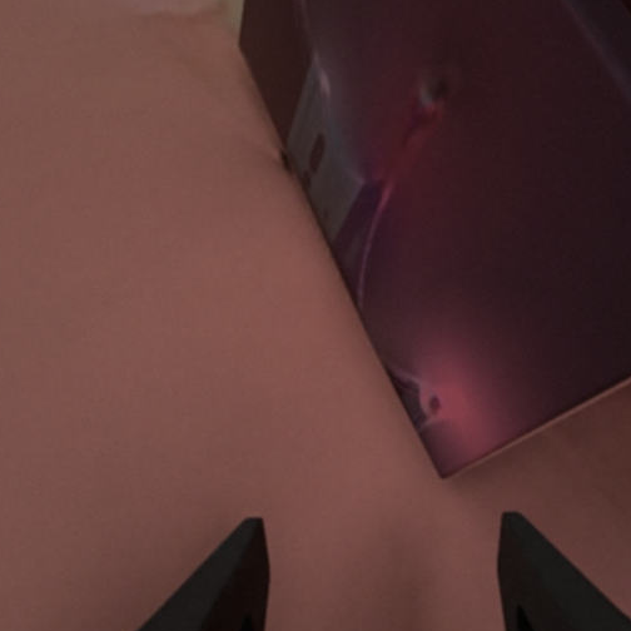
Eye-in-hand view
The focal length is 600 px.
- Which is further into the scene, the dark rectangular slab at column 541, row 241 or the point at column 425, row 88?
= point at column 425, row 88
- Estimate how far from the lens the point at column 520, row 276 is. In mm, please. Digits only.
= 112
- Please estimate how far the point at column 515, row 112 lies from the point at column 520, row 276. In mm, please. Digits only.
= 30
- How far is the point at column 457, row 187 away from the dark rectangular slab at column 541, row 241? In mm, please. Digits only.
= 26
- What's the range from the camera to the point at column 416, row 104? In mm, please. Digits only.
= 131
